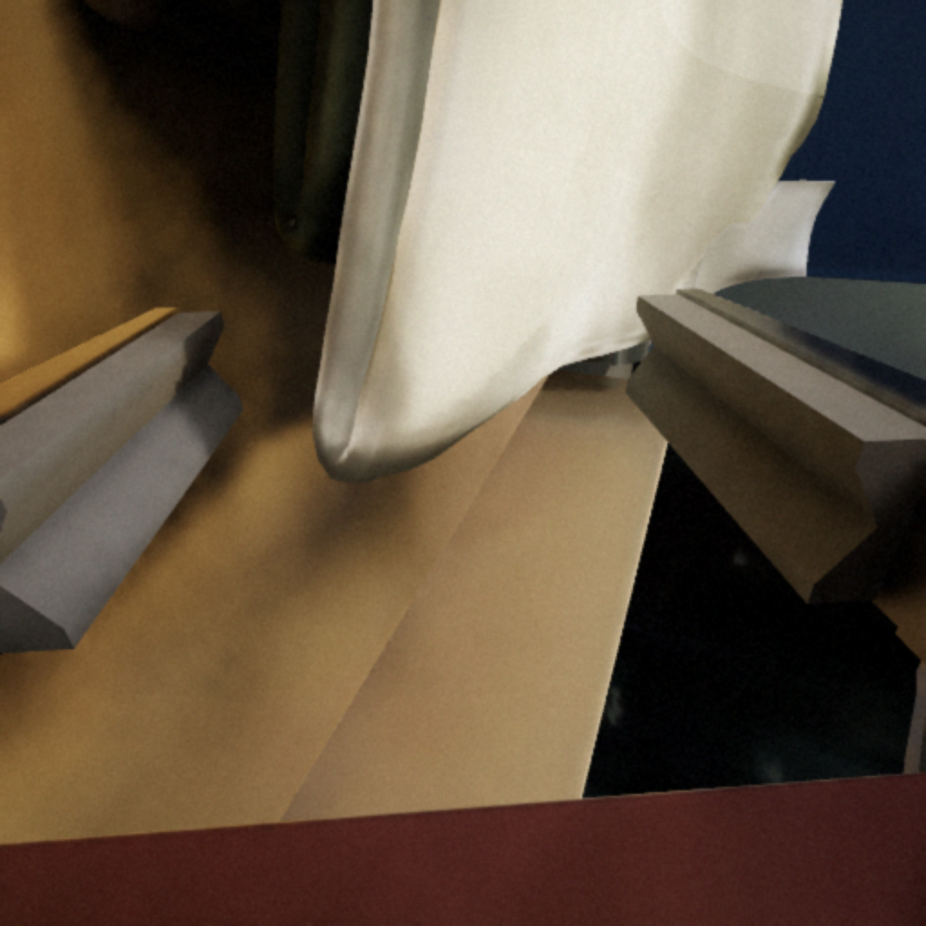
Operator: How far left/right, up/down and in/out from the fingertips is the surface at (599, 688), in centimetres? Return JSON. Count right and up and forward as positive.
Robot: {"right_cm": 8.8, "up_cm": -22.6, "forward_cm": 9.4}
Operator: the move, not forward, that aims the claw at the surface at (559, 612), in centimetres? Return JSON. Use signs: + is right and up.
Robot: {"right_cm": 7.7, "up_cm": -22.0}
Operator: How far in the gripper's pointing direction does the surface at (559, 612) lie beyond the fingertips, in centimetres? Return JSON.
Robot: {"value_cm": 14.8}
Operator: Question for the scene: gripper goes 11 centimetres ahead in its facing direction — is the surface at (440, 738) still beyond it? Return JSON.
Robot: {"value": false}
